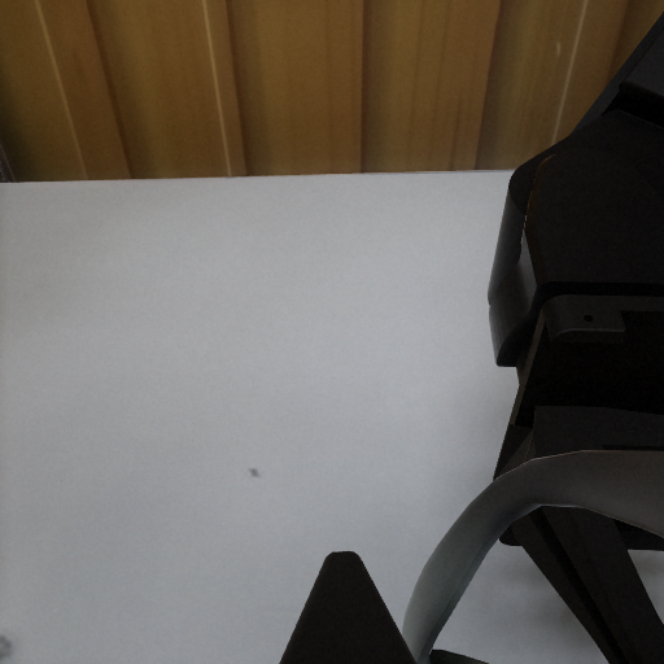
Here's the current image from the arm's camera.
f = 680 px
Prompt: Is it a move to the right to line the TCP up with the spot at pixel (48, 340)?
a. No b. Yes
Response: a

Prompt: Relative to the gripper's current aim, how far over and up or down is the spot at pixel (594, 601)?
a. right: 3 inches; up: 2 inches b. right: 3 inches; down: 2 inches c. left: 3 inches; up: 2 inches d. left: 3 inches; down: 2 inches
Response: b

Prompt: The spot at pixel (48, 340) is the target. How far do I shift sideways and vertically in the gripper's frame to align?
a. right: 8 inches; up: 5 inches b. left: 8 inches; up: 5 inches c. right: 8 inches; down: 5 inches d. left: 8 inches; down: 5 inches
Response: d

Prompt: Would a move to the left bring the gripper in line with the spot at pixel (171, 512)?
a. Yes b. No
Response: a

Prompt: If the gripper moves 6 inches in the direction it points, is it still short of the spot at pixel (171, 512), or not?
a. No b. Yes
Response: b

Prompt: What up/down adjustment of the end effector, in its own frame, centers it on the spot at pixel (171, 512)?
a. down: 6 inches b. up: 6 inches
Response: a

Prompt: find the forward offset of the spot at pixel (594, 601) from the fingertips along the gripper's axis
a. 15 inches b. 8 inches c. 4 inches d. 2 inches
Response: d

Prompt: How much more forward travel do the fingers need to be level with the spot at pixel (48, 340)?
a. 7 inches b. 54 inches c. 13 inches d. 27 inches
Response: c

